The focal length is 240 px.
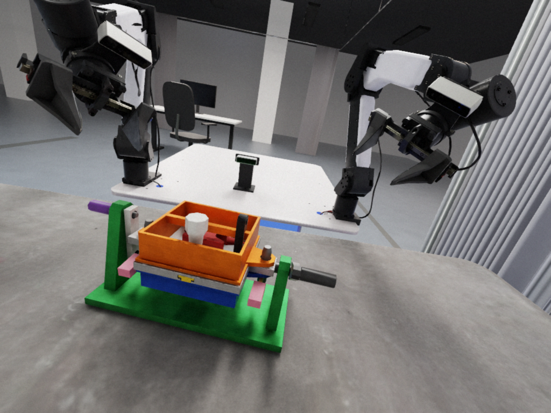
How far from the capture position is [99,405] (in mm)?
215

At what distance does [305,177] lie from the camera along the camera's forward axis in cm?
104.8

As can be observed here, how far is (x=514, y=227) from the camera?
1177 mm

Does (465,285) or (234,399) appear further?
(465,285)

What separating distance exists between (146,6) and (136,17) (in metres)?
0.073

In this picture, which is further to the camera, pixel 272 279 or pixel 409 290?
pixel 409 290

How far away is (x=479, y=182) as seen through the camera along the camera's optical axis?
4.664 feet

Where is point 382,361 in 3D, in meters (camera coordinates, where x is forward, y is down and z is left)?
(0.305, 0.195, -0.134)

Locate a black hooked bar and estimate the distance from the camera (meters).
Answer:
[239, 237], 0.293 meters

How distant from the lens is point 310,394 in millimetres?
254

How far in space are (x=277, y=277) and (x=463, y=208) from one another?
1674 millimetres

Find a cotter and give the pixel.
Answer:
(255,291)

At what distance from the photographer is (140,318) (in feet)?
0.991

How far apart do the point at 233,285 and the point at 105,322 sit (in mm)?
168

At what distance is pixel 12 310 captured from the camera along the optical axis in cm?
28.3

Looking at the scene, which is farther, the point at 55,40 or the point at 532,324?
the point at 532,324

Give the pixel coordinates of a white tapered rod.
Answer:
[199, 227]

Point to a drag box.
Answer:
(190,290)

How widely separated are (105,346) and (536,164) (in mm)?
1677

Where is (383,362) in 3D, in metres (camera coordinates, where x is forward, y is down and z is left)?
(0.304, 0.195, -0.135)

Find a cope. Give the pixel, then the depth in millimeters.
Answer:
(212, 264), 260 millimeters

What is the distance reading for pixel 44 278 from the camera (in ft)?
1.096

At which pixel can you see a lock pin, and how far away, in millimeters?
(98, 204), 310 millimeters
